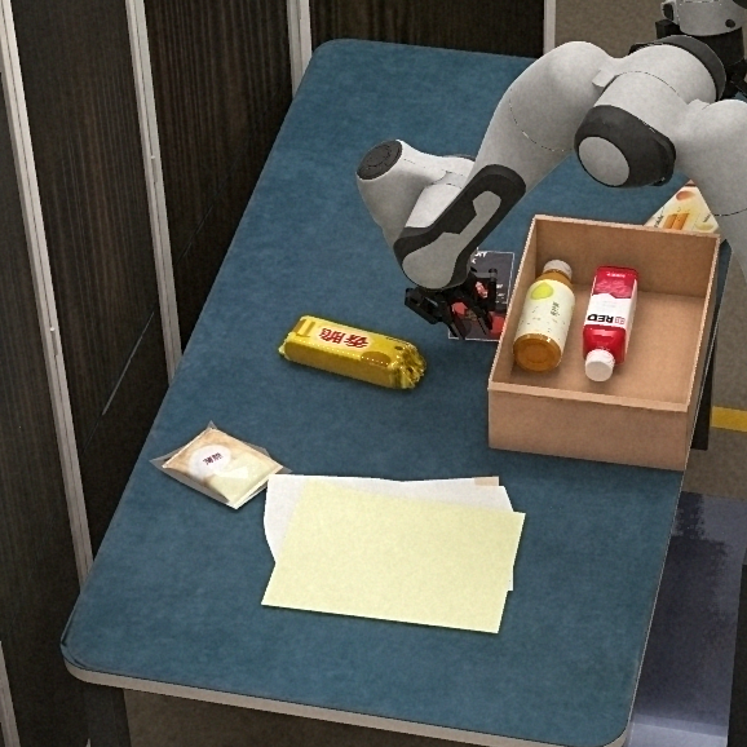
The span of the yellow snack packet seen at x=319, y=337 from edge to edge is 0.2 feet.
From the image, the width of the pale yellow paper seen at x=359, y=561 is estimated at 1.0 feet.
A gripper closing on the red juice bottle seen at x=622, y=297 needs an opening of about 0.2 feet.
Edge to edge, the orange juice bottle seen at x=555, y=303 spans 0.2 feet.
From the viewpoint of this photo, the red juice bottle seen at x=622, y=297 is 11.8 feet away.
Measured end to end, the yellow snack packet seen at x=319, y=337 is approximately 0.6 feet.
